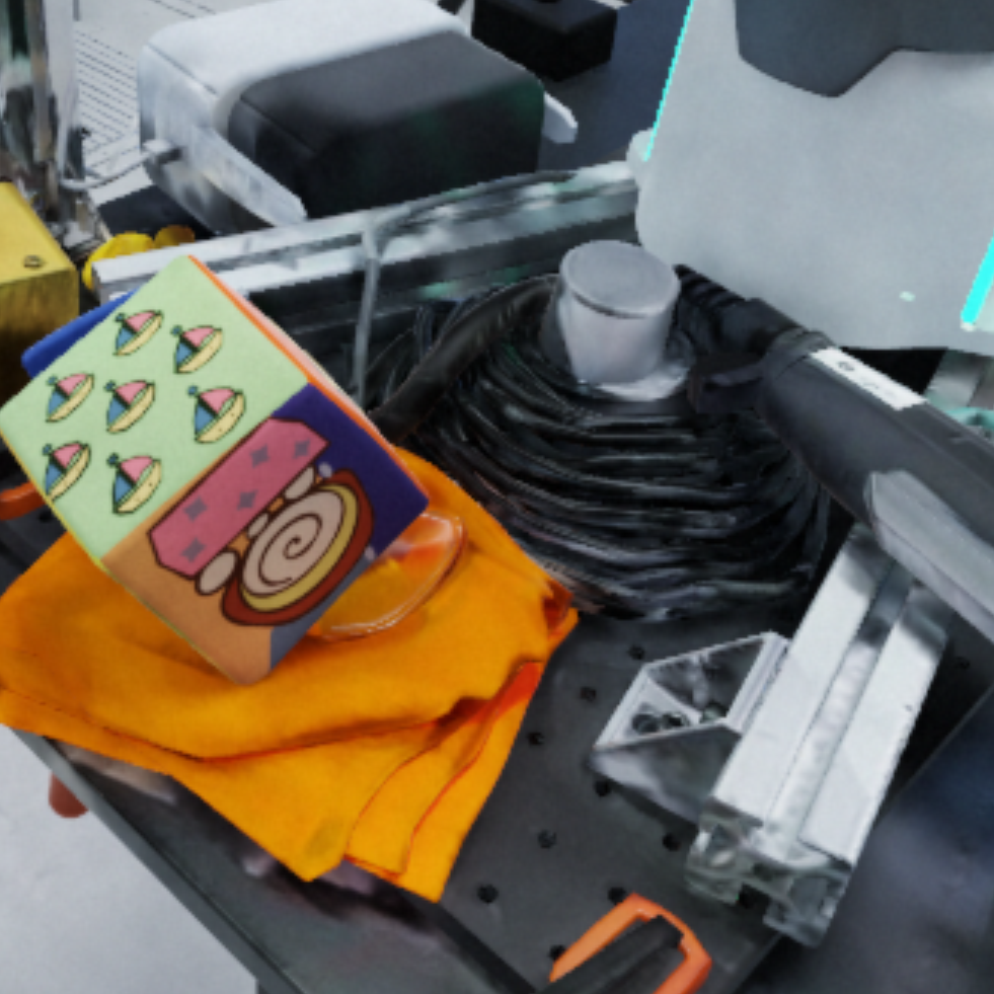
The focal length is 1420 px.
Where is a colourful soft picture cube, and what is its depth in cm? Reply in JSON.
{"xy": [156, 430], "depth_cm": 37.7}
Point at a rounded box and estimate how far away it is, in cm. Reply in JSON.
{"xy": [293, 126], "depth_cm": 57.9}
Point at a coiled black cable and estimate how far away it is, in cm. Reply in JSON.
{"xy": [484, 332], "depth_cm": 48.4}
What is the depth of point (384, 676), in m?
0.41
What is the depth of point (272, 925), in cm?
38.6
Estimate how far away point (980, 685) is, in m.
0.46
